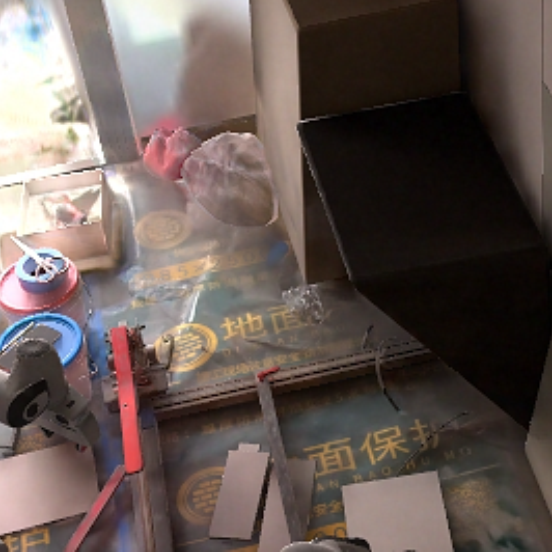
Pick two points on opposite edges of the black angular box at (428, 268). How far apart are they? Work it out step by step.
Physical size ≈ 42.1 cm
Edges: (367, 299), (531, 217)
Size in pixels = √((531 − 367)² + (299 − 217)²) = 183 px
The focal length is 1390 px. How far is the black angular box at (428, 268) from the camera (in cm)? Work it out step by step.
Depth = focal length × physical size / size in pixels = 1390 × 42.1 / 183 = 319.8 cm
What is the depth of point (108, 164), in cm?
424.8
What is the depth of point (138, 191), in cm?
414.1
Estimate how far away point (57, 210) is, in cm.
391.4
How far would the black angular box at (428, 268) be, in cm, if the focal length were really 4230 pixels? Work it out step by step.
Depth = focal length × physical size / size in pixels = 4230 × 42.1 / 183 = 973.1 cm
